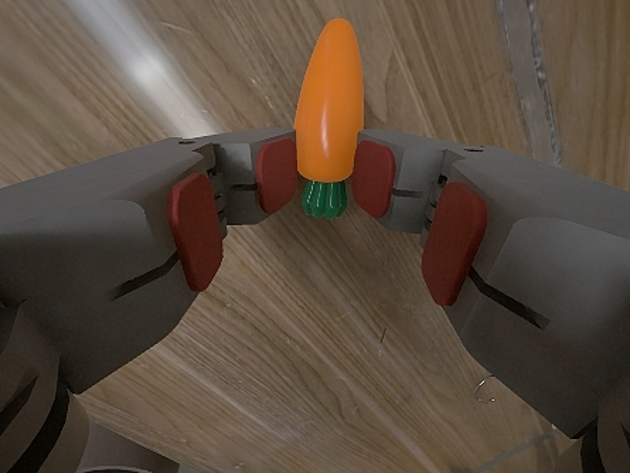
<question>Is it more than 6 centimeters from the camera to the orange toy carrot at pixel (331, 132)?
(A) No
(B) Yes</question>
<answer>B</answer>
<question>Please report how much more distance separates the camera from the spot at (516, 65) than from the spot at (255, 201).
(A) 4.0 centimeters
(B) 7.2 centimeters</question>
<answer>B</answer>
<question>Which is nearer to the camera, would you say: the spot at (558, 261) or the spot at (220, 160)?
(A) the spot at (558, 261)
(B) the spot at (220, 160)</question>
<answer>A</answer>
<question>depth of the spot at (278, 3)
(A) 94.7 centimeters
(B) 50.0 centimeters
(C) 26.4 centimeters
(D) 14.0 centimeters</question>
<answer>D</answer>
<question>I want to know how far the spot at (3, 145) is from the camera.
(A) 23.6 centimeters
(B) 14.1 centimeters
(C) 39.3 centimeters
(D) 8.5 centimeters</question>
<answer>B</answer>
<question>What depth does the camera see the spot at (200, 67) at?
(A) 14.4 centimeters
(B) 7.6 centimeters</question>
<answer>A</answer>
<question>How far apart, point to point, are the spot at (516, 65) and the spot at (278, 3)?
(A) 24.0 centimeters
(B) 16.2 centimeters</question>
<answer>B</answer>
